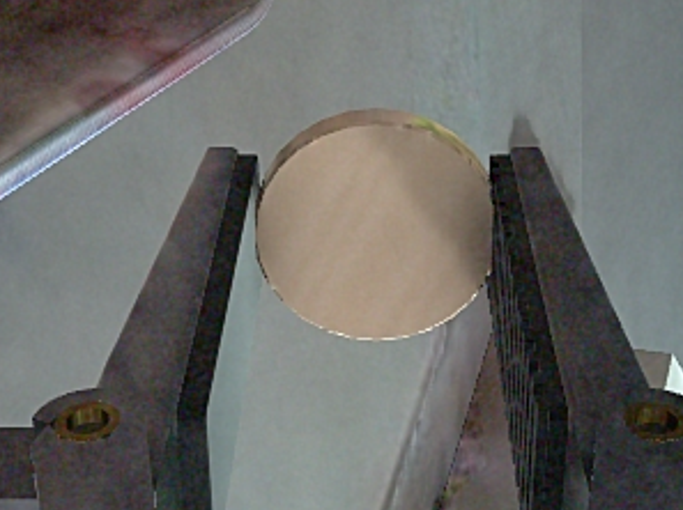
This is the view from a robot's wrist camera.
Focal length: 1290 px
Prompt: Looking at the wooden disc @ (382,203), how wide is it?
Options: 0.033 m | 0.018 m
Response: 0.033 m

Prompt: Guess how far the wooden disc @ (382,203) is from the lens.
Options: 0.093 m | 0.179 m | 0.048 m | 0.344 m
Response: 0.179 m

